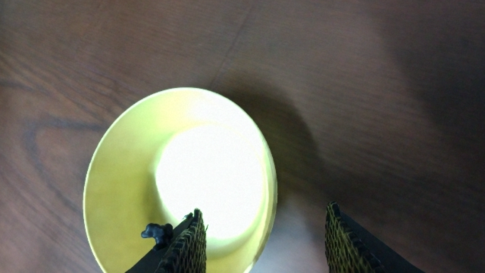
Query: Gripper-to-point <417, 54> alignment offset, please.
(A) 10.4 centimetres right, 5.7 centimetres down
(B) 10.4 centimetres left, 5.7 centimetres up
(C) 10.4 centimetres left, 5.7 centimetres down
(D) 10.4 centimetres right, 5.7 centimetres up
Result: (D) 10.4 centimetres right, 5.7 centimetres up
Query: Gripper-to-point <345, 118> alignment offset, please.
(A) 5.9 centimetres left, 1.7 centimetres up
(B) 5.9 centimetres right, 1.7 centimetres up
Result: (B) 5.9 centimetres right, 1.7 centimetres up
Query: Gripper-to-point <127, 134> alignment offset, please.
(A) 8.9 centimetres right, 0.7 centimetres up
(B) 8.9 centimetres left, 0.7 centimetres up
Result: (B) 8.9 centimetres left, 0.7 centimetres up
Query: Project the fingertip-to-point <127, 134> vector onto the approach axis: how long is it?
(A) 14.2 centimetres
(B) 7.3 centimetres
Result: (B) 7.3 centimetres
